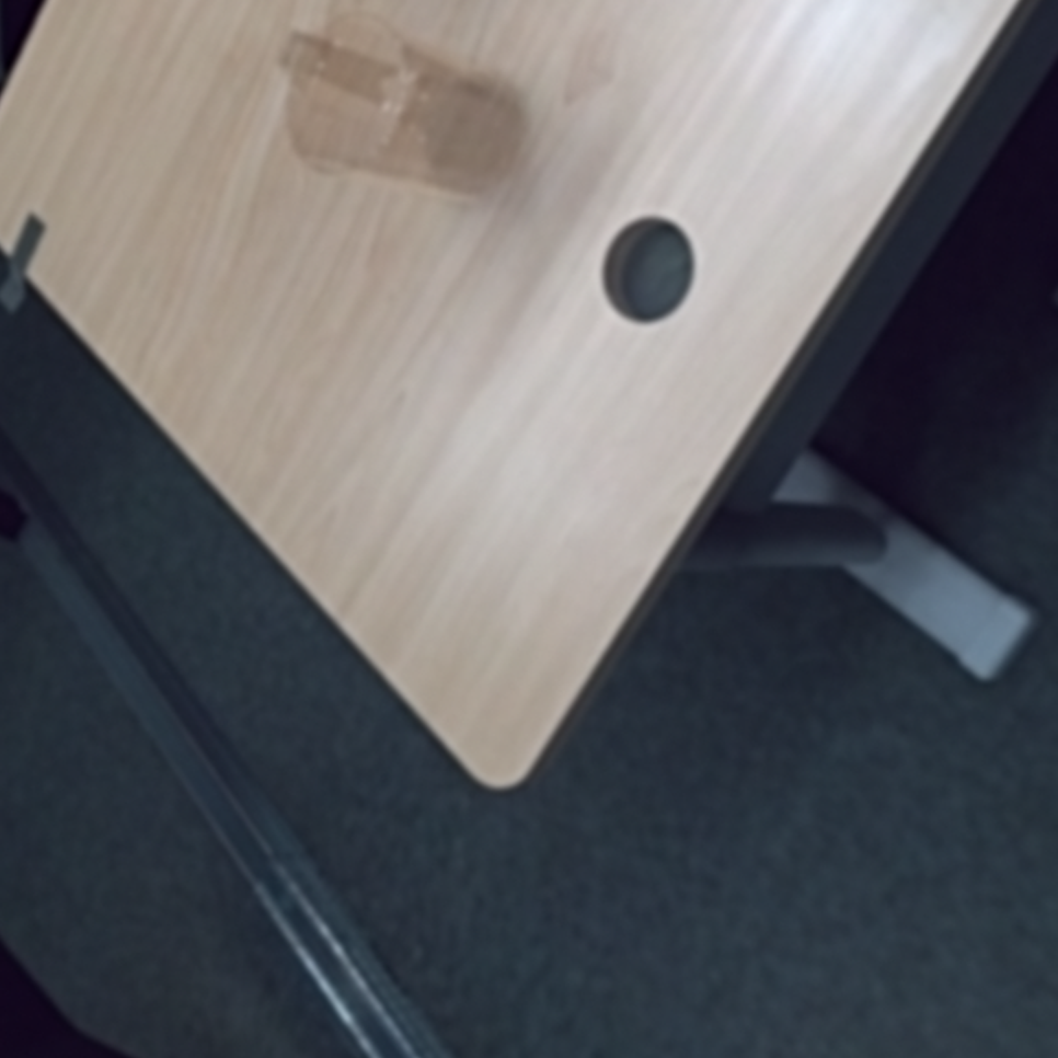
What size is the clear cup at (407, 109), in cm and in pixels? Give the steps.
True size ≈ 12.1 cm
Edge pixels: (289, 78), (528, 141)
Size in pixels = √((528 − 289)² + (141 − 78)²) = 247 px
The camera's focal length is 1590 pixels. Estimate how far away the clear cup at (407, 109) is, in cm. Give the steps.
Depth = focal length × true size ÷ size in pixels = 1590 × 12.1 ÷ 247 = 77.9 cm
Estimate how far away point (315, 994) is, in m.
1.649
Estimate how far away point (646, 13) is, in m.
0.757
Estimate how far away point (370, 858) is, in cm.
162.4
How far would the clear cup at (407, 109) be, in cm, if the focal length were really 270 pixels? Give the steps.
Depth = focal length × true size ÷ size in pixels = 270 × 12.1 ÷ 247 = 13.2 cm
